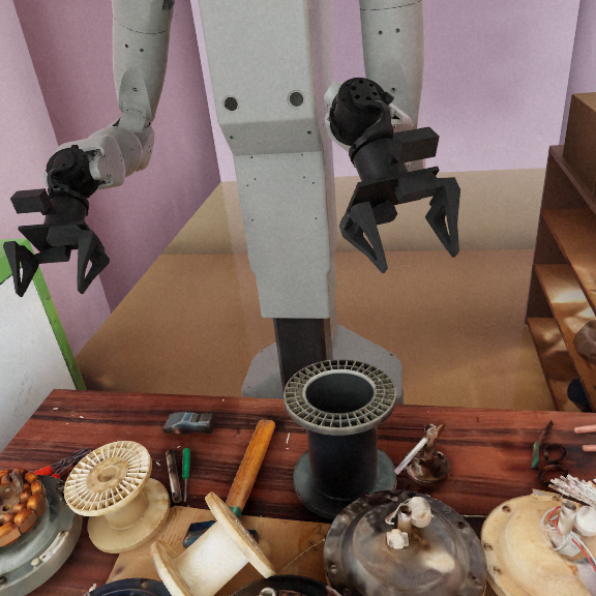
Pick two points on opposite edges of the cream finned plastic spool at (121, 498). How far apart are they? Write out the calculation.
Real size ~ 15.3 cm
Opposite edges: (91, 452), (148, 539)
Size in pixels = sqrt((148 - 91)**2 + (539 - 452)**2) = 104 px
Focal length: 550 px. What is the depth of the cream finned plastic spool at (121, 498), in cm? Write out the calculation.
Distance from the camera = focal length * real size / size in pixels = 550 * 15.3 / 104 = 80.9 cm
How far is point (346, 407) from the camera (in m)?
0.828
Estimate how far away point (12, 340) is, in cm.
152.5
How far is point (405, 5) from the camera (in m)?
0.955
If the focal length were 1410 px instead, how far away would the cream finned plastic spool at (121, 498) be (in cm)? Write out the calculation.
Distance from the camera = focal length * real size / size in pixels = 1410 * 15.3 / 104 = 207.4 cm
